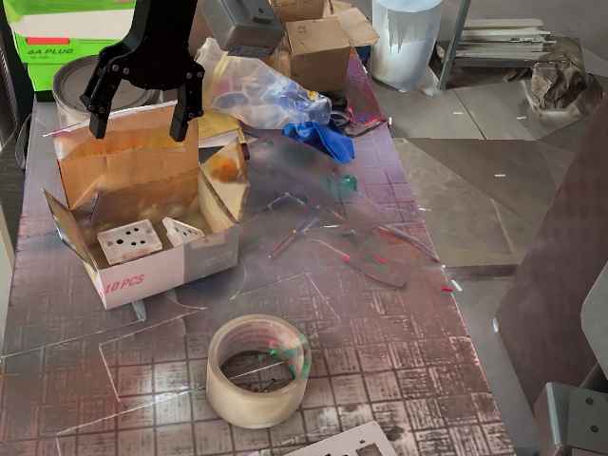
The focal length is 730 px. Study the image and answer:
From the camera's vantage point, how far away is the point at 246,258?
0.807 meters

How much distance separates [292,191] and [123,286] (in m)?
0.254

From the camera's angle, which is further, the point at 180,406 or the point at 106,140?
the point at 106,140

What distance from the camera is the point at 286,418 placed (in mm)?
674

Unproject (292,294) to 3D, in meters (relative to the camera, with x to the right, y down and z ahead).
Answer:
(-0.013, 0.071, 0.779)

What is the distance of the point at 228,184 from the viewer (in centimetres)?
77.4

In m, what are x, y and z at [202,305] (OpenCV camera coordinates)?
(-0.105, 0.080, 0.757)

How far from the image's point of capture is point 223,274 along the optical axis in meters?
0.789

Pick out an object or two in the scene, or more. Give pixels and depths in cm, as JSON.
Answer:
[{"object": "blue plastic bag", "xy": [338, 150], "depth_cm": 87.2}, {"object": "white socket module", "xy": [123, 239], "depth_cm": 77.5}, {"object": "clear tape roll", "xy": [223, 344], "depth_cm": 68.1}]

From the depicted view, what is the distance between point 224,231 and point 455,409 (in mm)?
288

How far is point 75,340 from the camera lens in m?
0.711

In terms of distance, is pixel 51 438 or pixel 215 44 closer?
pixel 51 438

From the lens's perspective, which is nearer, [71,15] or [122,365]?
[122,365]

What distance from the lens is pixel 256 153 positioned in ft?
3.060

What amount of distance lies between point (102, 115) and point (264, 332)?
0.249 m

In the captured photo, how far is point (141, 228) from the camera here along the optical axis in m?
0.789

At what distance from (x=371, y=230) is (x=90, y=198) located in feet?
1.047

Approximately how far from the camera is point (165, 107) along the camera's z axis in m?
0.758
